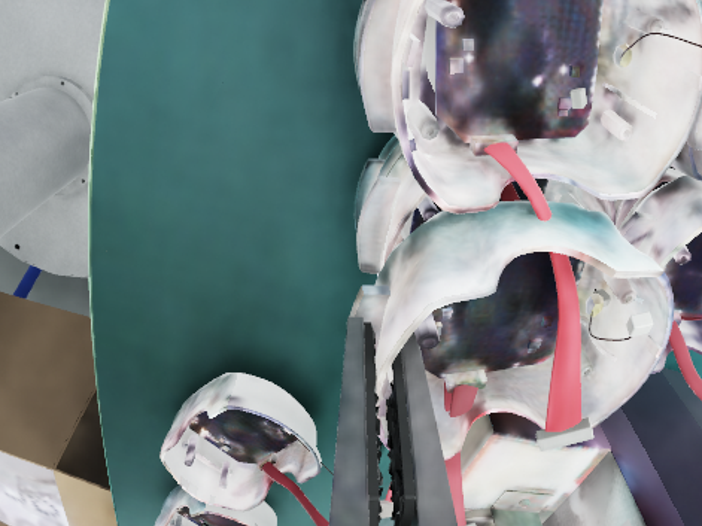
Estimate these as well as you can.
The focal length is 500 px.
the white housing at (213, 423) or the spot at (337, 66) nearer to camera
the spot at (337, 66)
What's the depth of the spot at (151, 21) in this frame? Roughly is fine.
approximately 18 centimeters
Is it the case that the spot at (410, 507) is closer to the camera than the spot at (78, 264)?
yes
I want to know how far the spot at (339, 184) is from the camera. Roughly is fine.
approximately 22 centimeters
